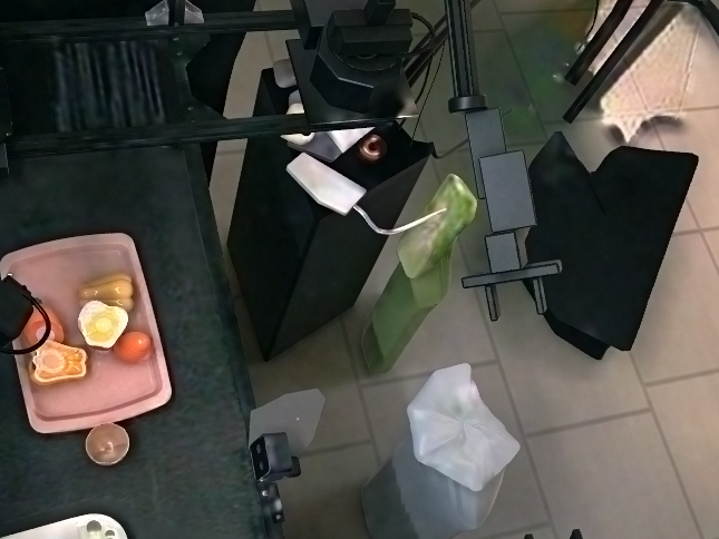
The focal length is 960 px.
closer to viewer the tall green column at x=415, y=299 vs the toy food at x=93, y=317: The toy food.
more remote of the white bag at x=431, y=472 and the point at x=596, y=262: The point at x=596, y=262.
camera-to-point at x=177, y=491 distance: 102cm.
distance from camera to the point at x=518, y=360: 204cm.
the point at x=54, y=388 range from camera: 104cm.
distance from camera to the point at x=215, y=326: 111cm.
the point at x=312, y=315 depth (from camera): 185cm.
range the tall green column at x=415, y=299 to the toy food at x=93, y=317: 68cm.
